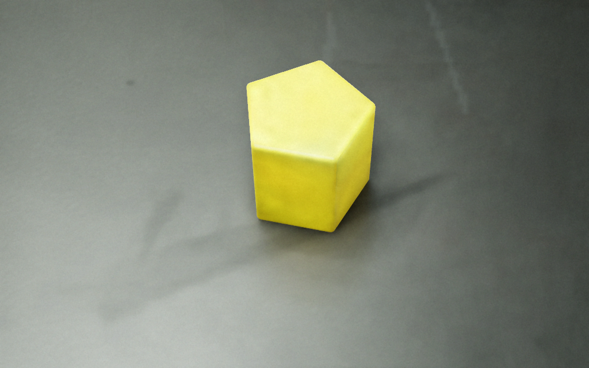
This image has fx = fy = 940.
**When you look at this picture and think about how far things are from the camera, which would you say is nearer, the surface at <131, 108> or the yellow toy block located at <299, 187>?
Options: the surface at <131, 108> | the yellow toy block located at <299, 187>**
the yellow toy block located at <299, 187>

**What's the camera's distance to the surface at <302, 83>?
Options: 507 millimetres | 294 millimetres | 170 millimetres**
294 millimetres

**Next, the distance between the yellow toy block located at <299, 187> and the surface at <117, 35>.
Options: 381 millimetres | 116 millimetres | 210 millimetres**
116 millimetres

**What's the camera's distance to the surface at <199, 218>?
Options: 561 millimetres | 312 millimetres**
312 millimetres

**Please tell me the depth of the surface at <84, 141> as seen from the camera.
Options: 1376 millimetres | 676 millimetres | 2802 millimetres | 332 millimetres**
332 millimetres

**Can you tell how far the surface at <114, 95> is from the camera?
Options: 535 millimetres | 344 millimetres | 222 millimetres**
344 millimetres

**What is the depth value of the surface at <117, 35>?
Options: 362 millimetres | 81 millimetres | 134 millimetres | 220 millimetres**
362 millimetres

